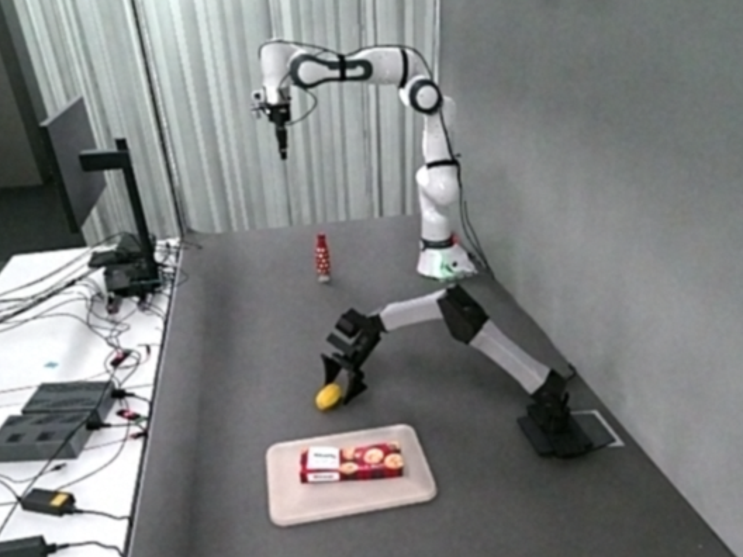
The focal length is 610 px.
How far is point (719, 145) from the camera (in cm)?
109.8
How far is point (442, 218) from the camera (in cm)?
224.2
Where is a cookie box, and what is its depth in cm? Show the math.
Pixel: (379, 455)
Edge pixels: (299, 466), (402, 459)
Apparent size = sqrt((402 - 299)^2 + (466 - 459)^2) = 103 px
Actual size ≈ 23.3 cm
Distance from the camera = focal length * actual size / apparent size = 610 * 23.3 / 103 = 138.0 cm
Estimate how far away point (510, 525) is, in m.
1.295
